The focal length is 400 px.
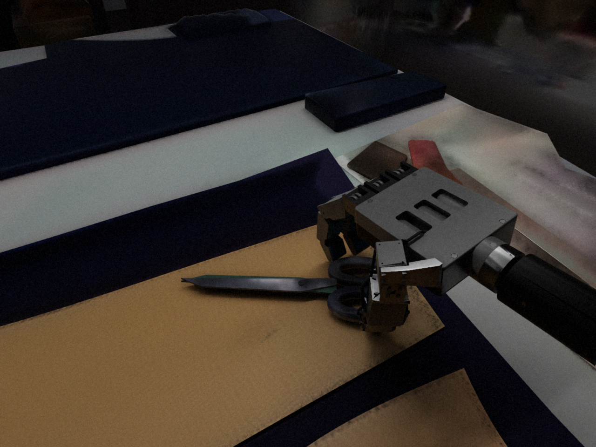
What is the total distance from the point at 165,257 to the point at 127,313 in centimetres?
10.2

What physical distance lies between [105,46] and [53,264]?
3.114 feet

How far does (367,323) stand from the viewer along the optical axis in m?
0.390

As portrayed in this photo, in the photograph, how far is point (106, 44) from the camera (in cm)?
126.4

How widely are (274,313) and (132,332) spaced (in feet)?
0.558

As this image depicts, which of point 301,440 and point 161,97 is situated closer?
point 301,440

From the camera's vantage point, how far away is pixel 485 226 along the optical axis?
358 mm

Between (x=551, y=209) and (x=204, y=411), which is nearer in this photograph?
(x=204, y=411)

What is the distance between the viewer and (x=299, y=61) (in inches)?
44.95

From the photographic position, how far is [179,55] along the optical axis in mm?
1184

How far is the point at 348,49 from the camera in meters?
1.218

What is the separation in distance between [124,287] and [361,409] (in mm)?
337

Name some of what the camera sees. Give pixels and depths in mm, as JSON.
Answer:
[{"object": "scissors", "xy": [335, 305], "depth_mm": 482}, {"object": "dark navy block", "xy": [328, 103], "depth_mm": 883}, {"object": "white sheet", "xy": [128, 35], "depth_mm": 1327}, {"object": "dark cloth", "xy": [193, 22], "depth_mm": 1349}]

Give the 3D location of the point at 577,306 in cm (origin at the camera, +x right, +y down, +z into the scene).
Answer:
(19.6, 5.8, 28.4)

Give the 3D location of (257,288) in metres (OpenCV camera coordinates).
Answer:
(-0.051, 0.082, 0.508)

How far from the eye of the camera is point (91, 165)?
0.765 meters

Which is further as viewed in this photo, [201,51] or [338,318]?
[201,51]

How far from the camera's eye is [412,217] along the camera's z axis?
1.303 ft
